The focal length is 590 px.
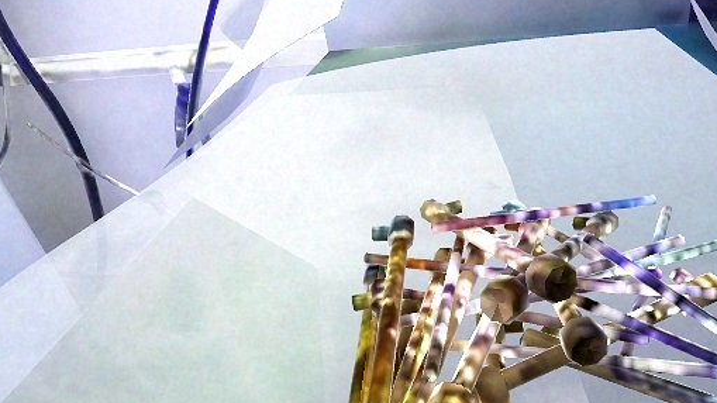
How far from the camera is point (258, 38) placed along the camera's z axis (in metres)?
0.261

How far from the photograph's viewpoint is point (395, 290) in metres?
0.168

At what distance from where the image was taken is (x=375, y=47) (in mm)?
430

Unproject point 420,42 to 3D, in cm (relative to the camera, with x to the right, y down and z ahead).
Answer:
(4.4, -11.3, 41.8)

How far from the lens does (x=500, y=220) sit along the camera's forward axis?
180 mm

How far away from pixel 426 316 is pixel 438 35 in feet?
0.942

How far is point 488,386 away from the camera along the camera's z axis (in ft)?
0.476

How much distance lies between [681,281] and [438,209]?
0.256 feet

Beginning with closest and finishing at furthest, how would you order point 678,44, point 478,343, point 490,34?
point 478,343 → point 678,44 → point 490,34

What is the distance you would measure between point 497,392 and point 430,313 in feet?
0.104

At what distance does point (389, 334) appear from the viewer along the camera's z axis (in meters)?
0.154

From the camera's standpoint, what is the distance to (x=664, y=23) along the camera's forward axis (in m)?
0.362

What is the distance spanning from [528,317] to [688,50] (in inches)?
9.50

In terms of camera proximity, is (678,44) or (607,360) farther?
(678,44)

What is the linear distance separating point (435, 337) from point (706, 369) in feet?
0.227

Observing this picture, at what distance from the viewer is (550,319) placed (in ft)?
0.537

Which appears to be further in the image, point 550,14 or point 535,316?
point 550,14

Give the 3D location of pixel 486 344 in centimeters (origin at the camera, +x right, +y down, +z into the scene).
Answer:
(3.3, 3.7, 15.1)

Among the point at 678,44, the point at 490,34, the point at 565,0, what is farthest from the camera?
the point at 490,34

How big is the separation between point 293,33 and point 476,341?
0.140 meters

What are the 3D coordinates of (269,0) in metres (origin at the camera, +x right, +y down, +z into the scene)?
(-0.043, -0.097, 0.288)

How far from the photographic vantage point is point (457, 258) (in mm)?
176

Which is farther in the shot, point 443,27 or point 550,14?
point 443,27
